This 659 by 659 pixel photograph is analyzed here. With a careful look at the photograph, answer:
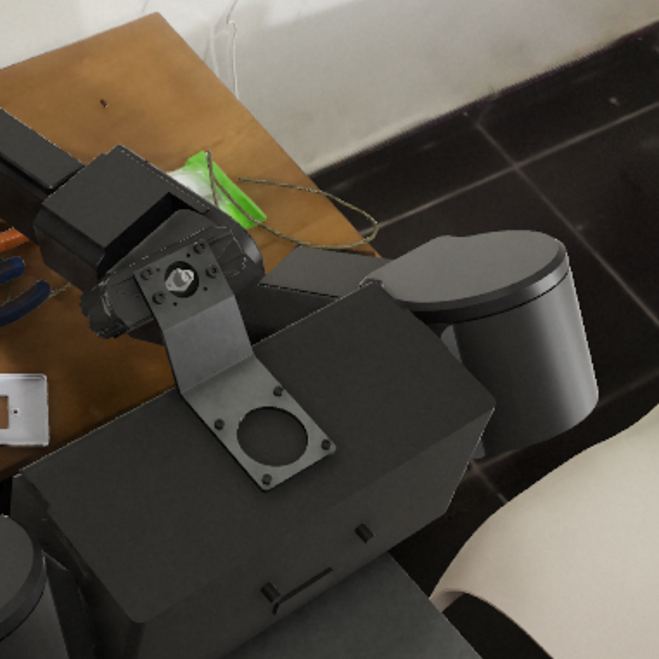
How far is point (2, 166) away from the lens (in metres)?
1.387

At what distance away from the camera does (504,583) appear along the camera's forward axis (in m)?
1.311

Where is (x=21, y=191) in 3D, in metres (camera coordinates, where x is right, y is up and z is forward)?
(-0.259, 0.117, 1.379)

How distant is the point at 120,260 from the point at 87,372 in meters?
0.221

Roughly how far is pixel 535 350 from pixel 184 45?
94.3 cm

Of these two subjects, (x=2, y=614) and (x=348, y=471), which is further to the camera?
(x=348, y=471)

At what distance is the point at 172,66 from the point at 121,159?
0.467 meters

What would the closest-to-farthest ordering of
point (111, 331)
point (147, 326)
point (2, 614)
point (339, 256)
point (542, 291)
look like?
point (2, 614)
point (111, 331)
point (542, 291)
point (339, 256)
point (147, 326)

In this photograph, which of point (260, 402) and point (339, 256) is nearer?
point (260, 402)

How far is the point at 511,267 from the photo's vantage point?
1021mm

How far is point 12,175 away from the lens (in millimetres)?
1381

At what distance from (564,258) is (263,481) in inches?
10.15

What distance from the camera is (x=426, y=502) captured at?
1.001 m

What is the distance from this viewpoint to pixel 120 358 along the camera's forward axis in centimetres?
155.6

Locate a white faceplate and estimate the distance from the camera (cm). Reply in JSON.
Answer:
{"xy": [23, 426], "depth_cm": 148.6}

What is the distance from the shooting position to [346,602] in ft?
3.251

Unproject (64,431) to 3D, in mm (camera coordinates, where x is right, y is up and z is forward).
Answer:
(-241, -93, 1493)

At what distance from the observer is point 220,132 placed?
1.769 meters
